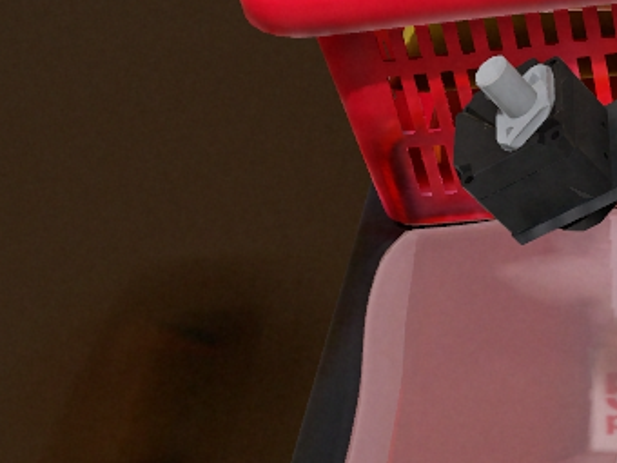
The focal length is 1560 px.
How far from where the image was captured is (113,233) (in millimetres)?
775

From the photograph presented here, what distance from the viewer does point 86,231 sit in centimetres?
78.2

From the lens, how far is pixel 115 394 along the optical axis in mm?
674

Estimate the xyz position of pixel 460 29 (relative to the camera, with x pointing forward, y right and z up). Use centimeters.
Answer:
(51.1, 4.9, 6.6)

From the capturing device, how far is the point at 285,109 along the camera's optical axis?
82.7 cm

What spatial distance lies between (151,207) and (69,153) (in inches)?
3.37

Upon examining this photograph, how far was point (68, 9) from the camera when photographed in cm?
98.7

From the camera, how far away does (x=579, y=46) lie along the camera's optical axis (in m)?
0.47

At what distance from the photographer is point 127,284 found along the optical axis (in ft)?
2.42

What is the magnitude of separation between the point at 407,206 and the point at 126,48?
430mm

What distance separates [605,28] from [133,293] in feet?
1.01

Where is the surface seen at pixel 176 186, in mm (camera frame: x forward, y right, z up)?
(794, -67, 23)

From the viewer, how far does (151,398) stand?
0.67 m

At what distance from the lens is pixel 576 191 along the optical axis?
0.32m

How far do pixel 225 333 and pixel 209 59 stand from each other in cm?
24.8

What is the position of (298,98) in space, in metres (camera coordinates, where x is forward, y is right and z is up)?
(0.832, -0.005, 0.070)
